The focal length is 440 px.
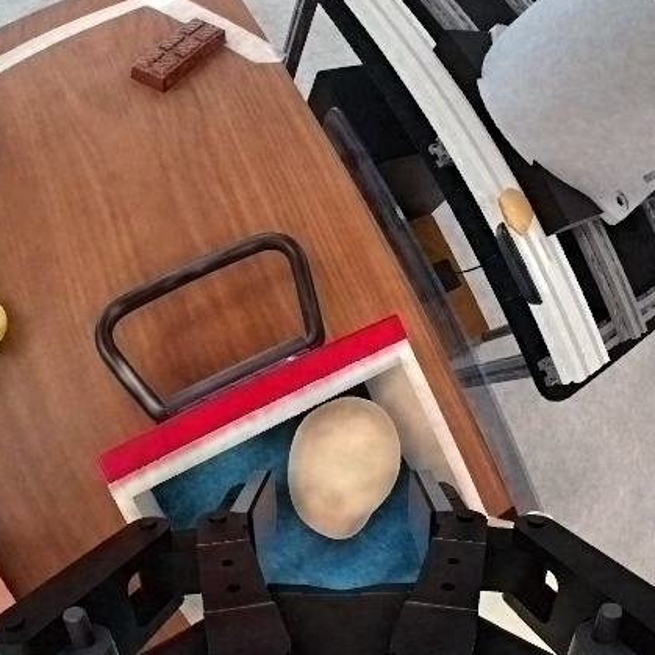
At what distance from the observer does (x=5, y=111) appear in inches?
8.54

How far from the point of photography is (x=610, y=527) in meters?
1.00

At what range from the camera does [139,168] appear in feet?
0.75

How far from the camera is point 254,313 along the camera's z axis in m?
0.23

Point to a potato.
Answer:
(343,483)

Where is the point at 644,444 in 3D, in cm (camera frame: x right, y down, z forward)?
(101.2, 34.3, 109.8)

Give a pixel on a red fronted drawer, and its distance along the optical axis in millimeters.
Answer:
(324, 375), 141 millimeters

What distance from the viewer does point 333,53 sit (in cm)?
111.7

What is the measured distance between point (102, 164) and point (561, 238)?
343 mm

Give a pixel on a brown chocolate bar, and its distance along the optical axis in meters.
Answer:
(196, 47), 0.242 meters

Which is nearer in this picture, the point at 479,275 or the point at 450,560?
the point at 450,560

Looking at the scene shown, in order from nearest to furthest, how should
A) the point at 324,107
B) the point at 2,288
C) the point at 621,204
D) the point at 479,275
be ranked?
the point at 2,288 < the point at 621,204 < the point at 324,107 < the point at 479,275

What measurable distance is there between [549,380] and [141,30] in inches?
15.55

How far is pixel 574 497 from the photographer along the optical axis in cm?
99.0

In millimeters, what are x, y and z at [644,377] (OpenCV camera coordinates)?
(1026, 129, 1151)

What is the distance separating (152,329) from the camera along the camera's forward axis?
0.21 metres

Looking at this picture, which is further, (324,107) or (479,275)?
(479,275)

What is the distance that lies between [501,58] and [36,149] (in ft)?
0.99

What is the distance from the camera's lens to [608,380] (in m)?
1.10

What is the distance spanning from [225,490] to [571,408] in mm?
1140
